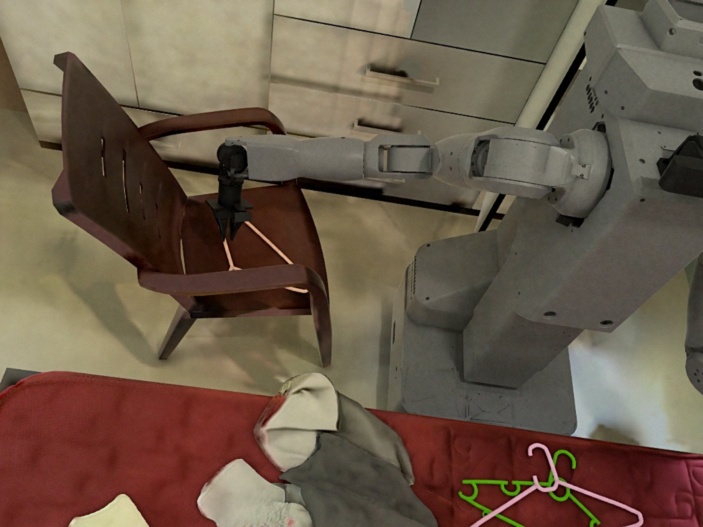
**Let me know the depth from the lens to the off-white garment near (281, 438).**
4.3 feet

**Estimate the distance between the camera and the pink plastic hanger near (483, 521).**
4.2 feet

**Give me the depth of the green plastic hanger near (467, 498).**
4.3 feet

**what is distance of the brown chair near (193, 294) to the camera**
4.4 feet

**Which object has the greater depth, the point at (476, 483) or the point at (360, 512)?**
The point at (476, 483)

